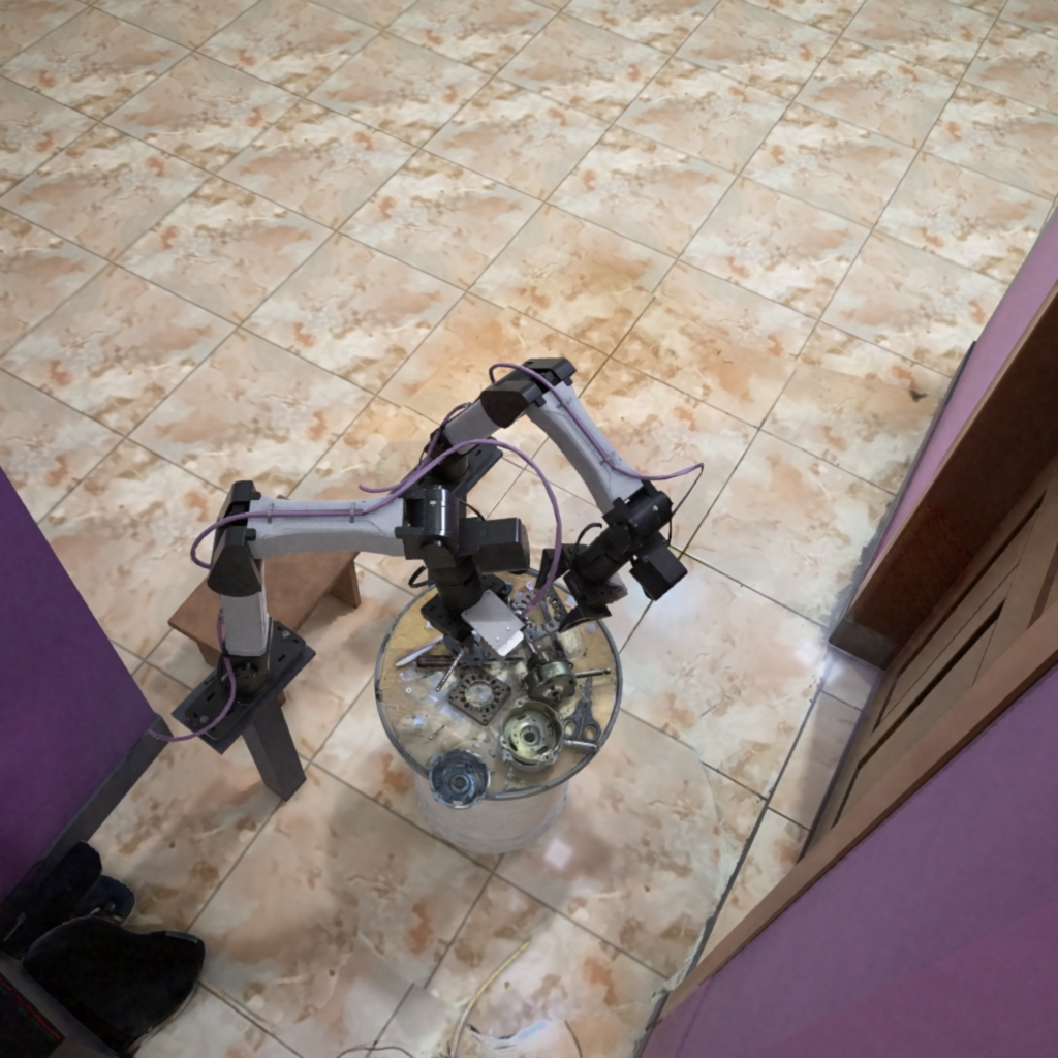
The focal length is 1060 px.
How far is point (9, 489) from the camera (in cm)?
134.2
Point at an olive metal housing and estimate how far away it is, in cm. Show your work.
Position in the image: (543, 718)
Edges: (518, 759), (545, 704)
Size in the image = √((545 - 518)² + (759 - 704)²) = 61 px
True size ≈ 9.2 cm
Distance from the camera = focal length × true size / size in the image = 1060 × 9.2 / 61 = 159.9 cm
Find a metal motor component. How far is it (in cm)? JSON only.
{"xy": [545, 673], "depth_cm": 158.4}
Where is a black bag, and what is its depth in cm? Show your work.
Position in the image: (166, 964)
Edges: (73, 918), (174, 1012)
Size in the image = √((174 - 73)² + (1012 - 918)²) = 138 px
True size ≈ 23.9 cm
Distance from the camera = focal length × true size / size in the image = 1060 × 23.9 / 138 = 183.6 cm
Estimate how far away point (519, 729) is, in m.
1.585
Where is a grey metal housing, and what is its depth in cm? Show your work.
Position in the image: (456, 756)
Edges: (429, 779), (489, 779)
Size in the image = 489 - 429 = 60 px
True size ≈ 8.8 cm
Distance from the camera = focal length × true size / size in the image = 1060 × 8.8 / 60 = 155.5 cm
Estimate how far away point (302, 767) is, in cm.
197.6
